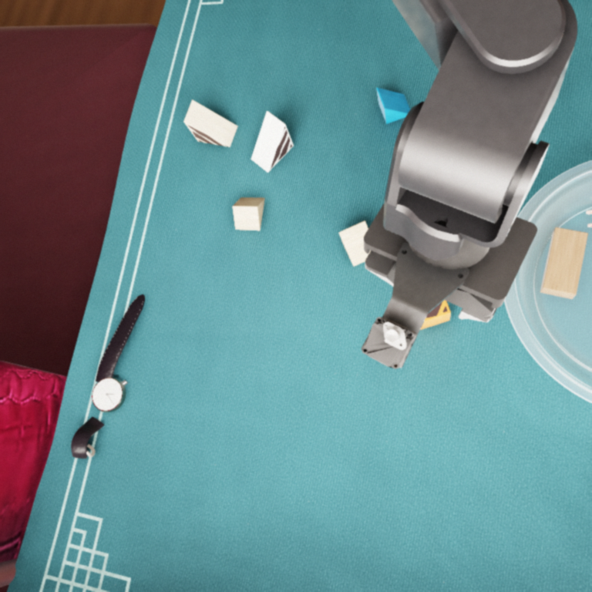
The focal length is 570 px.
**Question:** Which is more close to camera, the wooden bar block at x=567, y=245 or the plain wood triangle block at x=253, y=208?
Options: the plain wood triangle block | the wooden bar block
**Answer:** the wooden bar block

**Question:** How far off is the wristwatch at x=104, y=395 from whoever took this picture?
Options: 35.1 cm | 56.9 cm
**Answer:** 56.9 cm

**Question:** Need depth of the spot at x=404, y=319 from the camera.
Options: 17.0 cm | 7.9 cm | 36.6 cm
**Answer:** 36.6 cm

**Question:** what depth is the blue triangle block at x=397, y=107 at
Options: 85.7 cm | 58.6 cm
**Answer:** 58.6 cm

